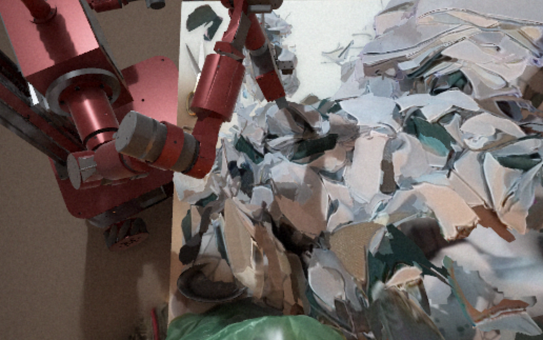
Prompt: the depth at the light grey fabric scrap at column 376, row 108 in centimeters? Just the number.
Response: 95.1

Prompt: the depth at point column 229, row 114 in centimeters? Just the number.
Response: 69.1

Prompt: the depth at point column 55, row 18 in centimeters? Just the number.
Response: 99.4

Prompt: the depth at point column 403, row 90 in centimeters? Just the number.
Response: 103.2

